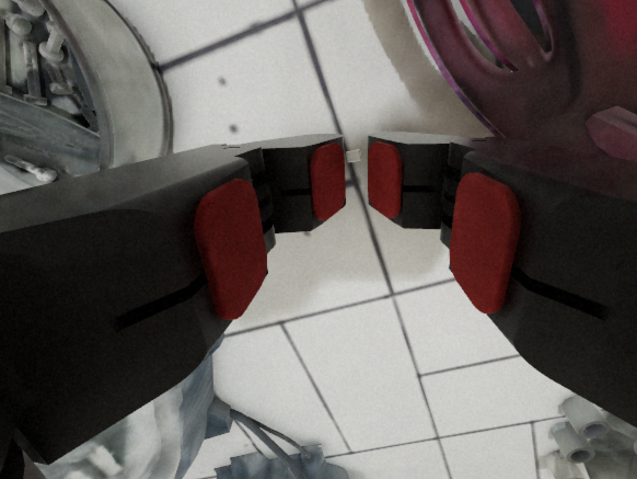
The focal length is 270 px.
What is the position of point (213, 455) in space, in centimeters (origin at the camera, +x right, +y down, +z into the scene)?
(-11.2, 24.5, 35.8)

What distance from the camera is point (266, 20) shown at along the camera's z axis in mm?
146

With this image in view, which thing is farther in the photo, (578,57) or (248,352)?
(248,352)

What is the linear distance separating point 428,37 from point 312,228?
0.095m

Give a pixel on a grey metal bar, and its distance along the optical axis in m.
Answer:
(14, 114), 0.164 m

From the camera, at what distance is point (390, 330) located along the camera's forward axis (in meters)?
0.238

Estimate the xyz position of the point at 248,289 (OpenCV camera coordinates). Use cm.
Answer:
(-1.8, 1.3, 8.2)

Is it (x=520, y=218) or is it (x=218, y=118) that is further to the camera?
(x=218, y=118)

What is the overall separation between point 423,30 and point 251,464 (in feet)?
1.384

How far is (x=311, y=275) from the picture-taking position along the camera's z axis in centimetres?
22.2

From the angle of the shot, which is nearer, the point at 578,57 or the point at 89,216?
the point at 89,216

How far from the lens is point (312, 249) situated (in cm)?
21.1

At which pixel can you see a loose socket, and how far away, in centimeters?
[569,449], 24.8 centimeters

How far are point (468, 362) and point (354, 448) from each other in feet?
0.570

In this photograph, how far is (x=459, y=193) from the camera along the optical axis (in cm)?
7.3

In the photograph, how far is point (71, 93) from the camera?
180 mm

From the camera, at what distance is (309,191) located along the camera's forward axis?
124mm

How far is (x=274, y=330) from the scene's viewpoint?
0.254 meters

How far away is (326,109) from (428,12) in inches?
2.97
